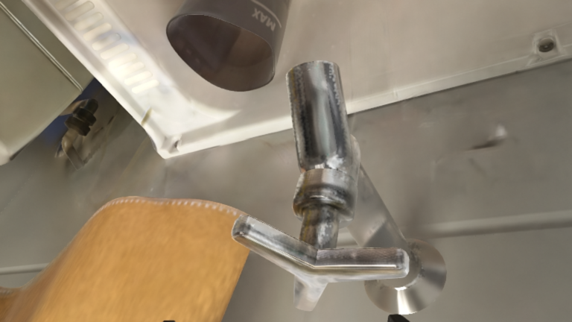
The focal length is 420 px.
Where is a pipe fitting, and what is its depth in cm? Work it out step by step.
Location: (85, 115)
Edges: (67, 156), (82, 99)
Apparent size = sqrt((82 - 67)**2 + (156 - 99)**2) = 59 px
True size ~ 8.1 cm
Depth = focal length * true size / apparent size = 420 * 8.1 / 59 = 57.7 cm
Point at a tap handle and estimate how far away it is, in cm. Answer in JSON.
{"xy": [282, 251], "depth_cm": 13.0}
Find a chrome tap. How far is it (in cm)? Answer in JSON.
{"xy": [337, 200], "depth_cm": 14.6}
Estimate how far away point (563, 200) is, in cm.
20.9
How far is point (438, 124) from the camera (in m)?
0.287
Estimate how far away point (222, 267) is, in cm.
21.0
